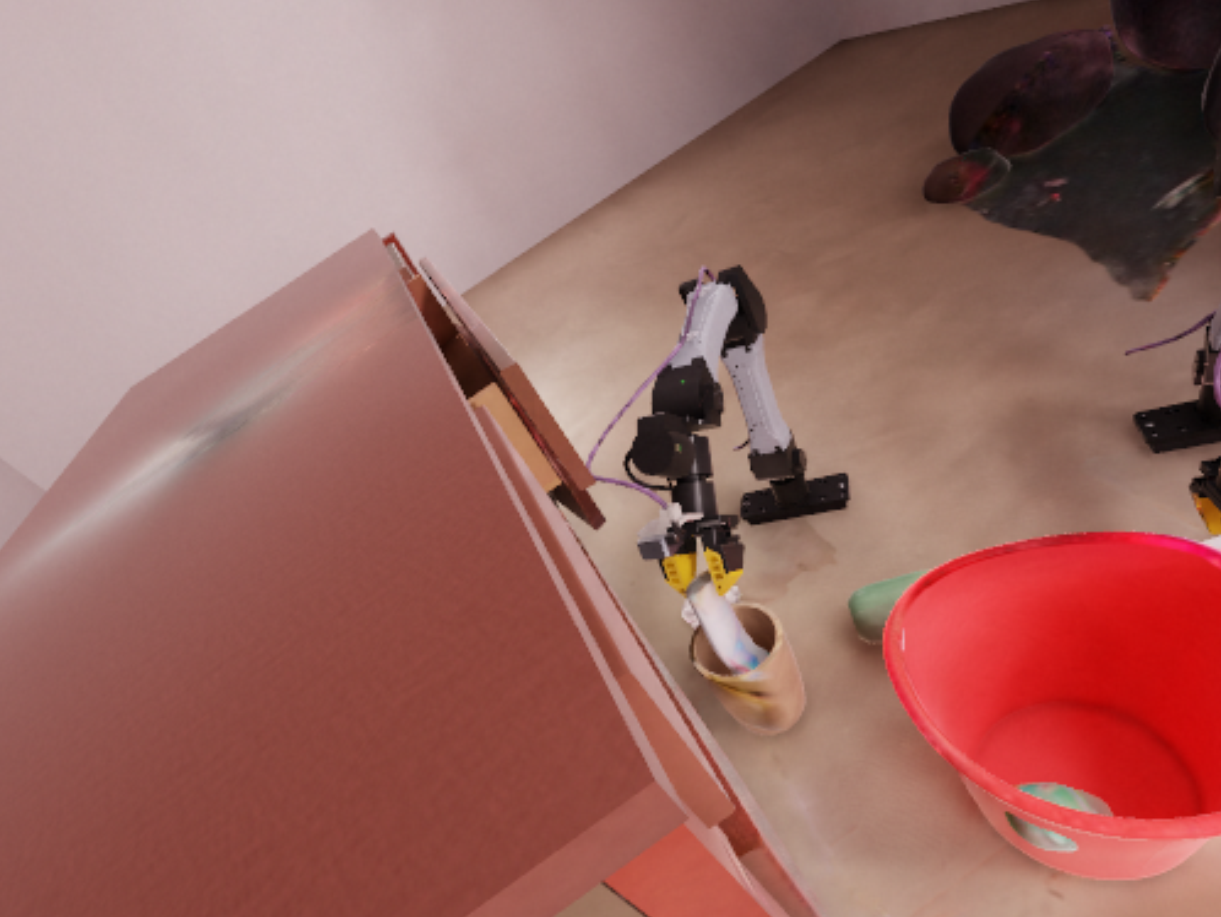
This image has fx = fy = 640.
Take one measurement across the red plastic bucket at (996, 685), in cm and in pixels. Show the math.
Physical span ≈ 28.6 cm
Edges: (1059, 535), (1203, 843)
Apparent span = √((1203 − 1059)² + (843 − 535)²) = 340 px
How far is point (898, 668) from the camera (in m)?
0.60
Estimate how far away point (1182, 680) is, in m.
0.66
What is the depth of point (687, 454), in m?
0.75
